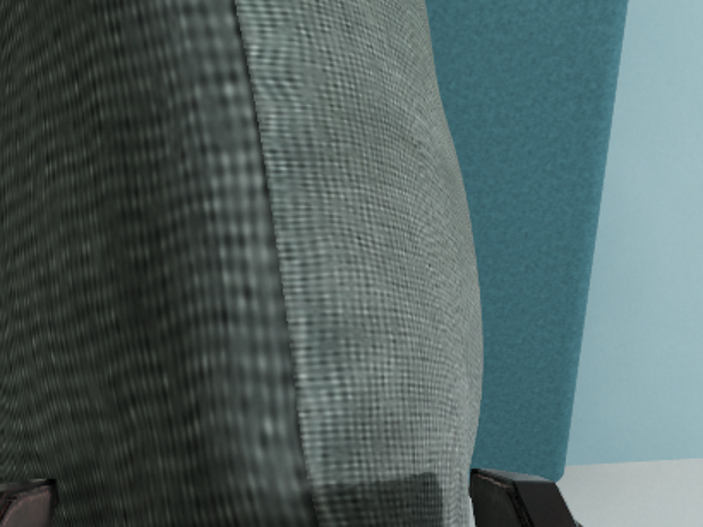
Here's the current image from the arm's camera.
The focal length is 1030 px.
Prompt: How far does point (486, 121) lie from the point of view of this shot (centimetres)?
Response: about 113.9 cm

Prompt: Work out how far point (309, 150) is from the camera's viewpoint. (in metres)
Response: about 0.211 m

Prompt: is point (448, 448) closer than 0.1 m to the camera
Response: nope

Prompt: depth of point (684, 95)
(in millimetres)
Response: about 1228 mm

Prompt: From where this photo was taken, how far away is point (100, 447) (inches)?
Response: about 7.7 in

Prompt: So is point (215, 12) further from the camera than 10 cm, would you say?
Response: yep

